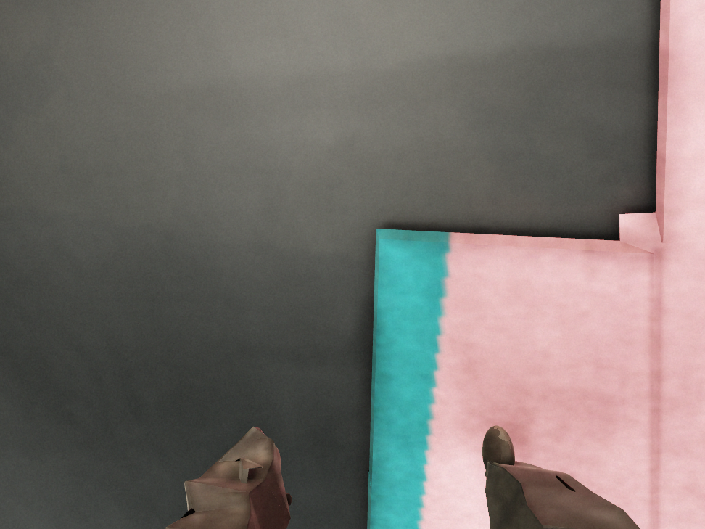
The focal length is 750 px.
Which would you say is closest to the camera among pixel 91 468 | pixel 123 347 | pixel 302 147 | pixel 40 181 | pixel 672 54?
pixel 672 54

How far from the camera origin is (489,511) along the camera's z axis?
0.459 feet

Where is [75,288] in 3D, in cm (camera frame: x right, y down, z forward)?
(-6.8, 0.6, 18.4)

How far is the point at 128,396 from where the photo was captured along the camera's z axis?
0.20 meters

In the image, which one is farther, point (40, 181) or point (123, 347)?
point (123, 347)

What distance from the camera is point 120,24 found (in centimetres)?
14.4

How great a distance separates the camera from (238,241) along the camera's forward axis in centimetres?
16.4

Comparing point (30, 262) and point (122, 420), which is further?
point (122, 420)

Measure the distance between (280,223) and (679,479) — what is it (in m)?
0.10

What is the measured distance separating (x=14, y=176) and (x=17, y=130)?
0.01 meters

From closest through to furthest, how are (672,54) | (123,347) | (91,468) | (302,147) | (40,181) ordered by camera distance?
(672,54), (302,147), (40,181), (123,347), (91,468)

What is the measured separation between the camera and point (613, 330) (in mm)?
146

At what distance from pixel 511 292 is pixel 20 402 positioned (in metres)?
0.15

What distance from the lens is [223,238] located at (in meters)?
0.17

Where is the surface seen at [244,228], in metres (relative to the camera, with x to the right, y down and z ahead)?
(-0.023, -0.008, 0.162)

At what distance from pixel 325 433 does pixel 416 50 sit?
10.0 centimetres

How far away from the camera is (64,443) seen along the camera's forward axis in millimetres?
218

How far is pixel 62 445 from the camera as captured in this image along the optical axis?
0.22m

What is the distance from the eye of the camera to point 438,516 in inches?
7.35

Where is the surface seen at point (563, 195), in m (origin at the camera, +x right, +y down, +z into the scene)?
(0.039, -0.013, 0.140)

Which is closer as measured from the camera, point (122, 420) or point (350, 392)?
point (350, 392)

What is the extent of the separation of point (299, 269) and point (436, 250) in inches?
1.31
